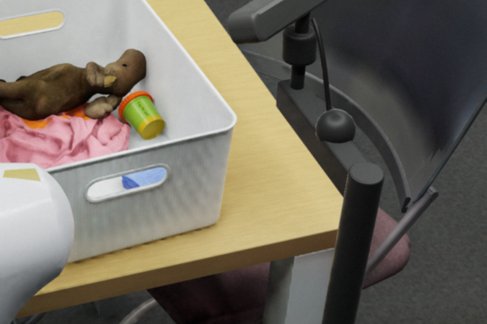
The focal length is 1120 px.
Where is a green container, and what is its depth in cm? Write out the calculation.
Position in the image: (142, 107)
Edge pixels: (126, 97), (160, 132)
Apparent size = √((160 - 126)² + (132 - 97)²) = 49 px
Actual size ≈ 6.8 cm
Depth = focal length · actual size / apparent size = 1120 · 6.8 / 49 = 155.4 cm
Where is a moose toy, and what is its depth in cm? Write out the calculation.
Position in the image: (57, 93)
Edge pixels: (0, 105), (143, 78)
Apparent size = √((143 - 0)² + (105 - 78)²) = 146 px
Actual size ≈ 20.0 cm
Depth = focal length · actual size / apparent size = 1120 · 20.0 / 146 = 153.4 cm
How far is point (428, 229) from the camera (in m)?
2.917
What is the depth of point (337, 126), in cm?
101.8
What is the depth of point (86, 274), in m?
1.319
